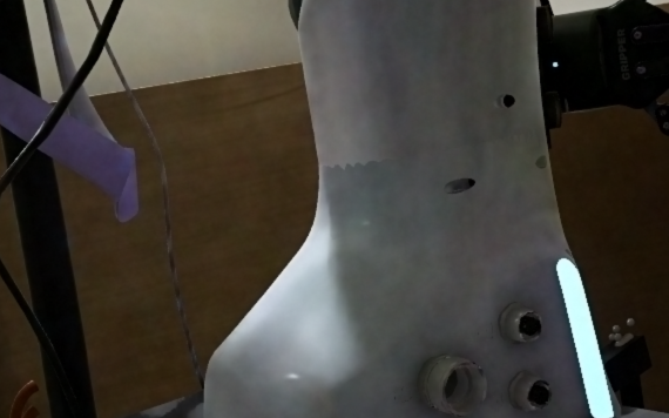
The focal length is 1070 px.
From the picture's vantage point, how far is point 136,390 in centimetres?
118.6

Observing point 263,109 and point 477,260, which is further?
point 263,109

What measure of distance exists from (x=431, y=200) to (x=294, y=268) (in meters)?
0.07

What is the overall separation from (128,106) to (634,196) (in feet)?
2.27

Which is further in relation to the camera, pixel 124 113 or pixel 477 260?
pixel 124 113

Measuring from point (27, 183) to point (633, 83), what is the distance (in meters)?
0.45

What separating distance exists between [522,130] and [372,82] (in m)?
0.07

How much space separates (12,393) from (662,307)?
2.841 ft

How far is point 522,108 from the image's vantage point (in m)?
0.48

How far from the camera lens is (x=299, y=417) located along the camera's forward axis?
43.2cm

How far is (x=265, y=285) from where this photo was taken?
1240 millimetres

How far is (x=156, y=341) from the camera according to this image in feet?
3.91

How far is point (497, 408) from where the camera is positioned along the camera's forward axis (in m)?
0.46

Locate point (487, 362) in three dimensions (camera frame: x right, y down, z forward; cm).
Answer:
(6.6, 6.6, 45.7)

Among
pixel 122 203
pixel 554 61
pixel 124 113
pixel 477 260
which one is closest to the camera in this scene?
pixel 477 260

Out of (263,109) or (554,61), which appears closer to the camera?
(554,61)

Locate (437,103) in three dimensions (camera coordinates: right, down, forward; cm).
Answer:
(4.4, -4.5, 46.4)

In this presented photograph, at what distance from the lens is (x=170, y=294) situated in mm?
1196

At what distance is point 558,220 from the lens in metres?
0.50

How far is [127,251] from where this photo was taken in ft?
3.85

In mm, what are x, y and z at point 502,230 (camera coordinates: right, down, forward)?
(74, 10, 471)

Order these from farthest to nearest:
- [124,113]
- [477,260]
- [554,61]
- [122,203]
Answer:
[124,113], [554,61], [122,203], [477,260]

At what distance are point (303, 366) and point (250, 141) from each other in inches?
31.56
